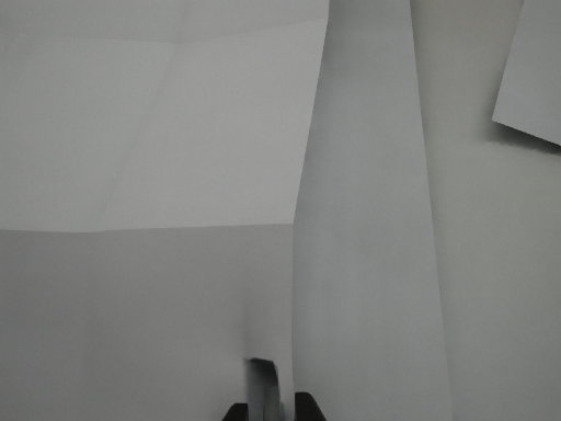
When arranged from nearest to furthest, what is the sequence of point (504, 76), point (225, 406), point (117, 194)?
point (225, 406)
point (117, 194)
point (504, 76)

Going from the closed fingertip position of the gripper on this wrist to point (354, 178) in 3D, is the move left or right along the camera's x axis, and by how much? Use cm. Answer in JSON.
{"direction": "right", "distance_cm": 2.8}

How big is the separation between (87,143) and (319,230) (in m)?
0.08

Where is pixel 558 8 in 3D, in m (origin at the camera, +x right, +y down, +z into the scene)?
(0.109, -0.079, 0.204)

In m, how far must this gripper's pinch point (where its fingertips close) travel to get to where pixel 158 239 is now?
0.05

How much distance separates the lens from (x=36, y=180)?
0.14 meters

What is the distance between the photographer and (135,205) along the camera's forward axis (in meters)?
0.13

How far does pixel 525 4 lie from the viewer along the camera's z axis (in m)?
0.21

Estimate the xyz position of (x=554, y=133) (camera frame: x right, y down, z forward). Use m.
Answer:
(0.096, -0.027, 0.181)

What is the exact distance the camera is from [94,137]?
0.15 metres

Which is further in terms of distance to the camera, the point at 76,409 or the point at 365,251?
the point at 365,251

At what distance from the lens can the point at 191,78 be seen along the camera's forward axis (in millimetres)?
157

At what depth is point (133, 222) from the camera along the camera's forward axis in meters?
0.12

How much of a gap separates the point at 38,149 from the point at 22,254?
3.3 centimetres

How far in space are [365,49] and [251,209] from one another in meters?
0.12

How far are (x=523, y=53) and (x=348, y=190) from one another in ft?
0.28

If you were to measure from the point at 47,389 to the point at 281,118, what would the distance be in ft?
0.28

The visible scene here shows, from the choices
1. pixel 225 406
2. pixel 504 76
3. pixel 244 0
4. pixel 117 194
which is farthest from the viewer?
pixel 504 76

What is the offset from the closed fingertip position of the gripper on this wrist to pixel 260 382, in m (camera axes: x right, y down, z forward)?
(-0.003, -0.006, 0.007)

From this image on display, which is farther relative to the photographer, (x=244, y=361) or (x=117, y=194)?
(x=117, y=194)

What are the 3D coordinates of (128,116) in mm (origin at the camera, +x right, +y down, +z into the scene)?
(-44, -27, 152)

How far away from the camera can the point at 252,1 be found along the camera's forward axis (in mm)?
168

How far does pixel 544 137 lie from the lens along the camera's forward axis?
0.18 metres

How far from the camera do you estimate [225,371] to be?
112 millimetres

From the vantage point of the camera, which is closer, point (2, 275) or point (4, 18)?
point (2, 275)

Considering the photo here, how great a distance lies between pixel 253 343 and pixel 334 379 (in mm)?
63
